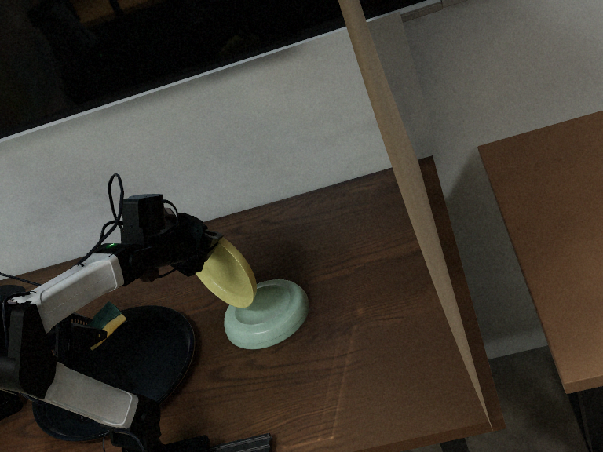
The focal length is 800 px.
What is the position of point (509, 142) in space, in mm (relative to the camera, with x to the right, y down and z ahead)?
(483, -194, 1855)

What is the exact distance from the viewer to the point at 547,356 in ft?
7.470

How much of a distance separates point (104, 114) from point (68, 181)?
0.216 meters

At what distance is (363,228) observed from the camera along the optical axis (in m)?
1.781

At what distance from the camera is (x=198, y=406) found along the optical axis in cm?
151.5

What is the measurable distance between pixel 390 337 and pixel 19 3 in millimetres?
1065

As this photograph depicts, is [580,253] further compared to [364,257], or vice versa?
[364,257]

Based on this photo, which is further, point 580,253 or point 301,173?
point 301,173

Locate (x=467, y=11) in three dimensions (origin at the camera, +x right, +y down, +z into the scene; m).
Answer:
(0.357, -0.461, 1.714)

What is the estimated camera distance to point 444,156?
192.8 cm

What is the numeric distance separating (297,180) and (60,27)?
646 millimetres

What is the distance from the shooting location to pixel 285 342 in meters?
1.575

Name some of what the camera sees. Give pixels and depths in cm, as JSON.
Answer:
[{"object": "pale yellow plate", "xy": [226, 272], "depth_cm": 158.9}]

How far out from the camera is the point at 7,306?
1136mm

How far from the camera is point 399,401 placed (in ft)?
4.479

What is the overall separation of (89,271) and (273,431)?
44.3 cm

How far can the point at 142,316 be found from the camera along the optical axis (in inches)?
70.31

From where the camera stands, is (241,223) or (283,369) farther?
(241,223)
